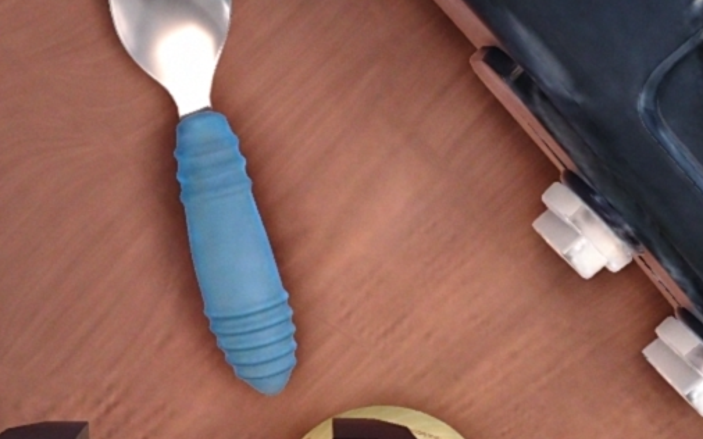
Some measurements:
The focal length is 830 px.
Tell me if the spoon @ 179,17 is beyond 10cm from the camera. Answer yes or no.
yes
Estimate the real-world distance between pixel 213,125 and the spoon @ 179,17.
It's about 3cm.
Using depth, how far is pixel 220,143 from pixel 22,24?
Around 6cm.
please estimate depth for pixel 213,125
22cm from the camera.
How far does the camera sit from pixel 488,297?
Depth: 24cm.
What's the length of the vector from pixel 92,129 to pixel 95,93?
It's about 1cm.
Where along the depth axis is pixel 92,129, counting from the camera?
I'd say 23cm.
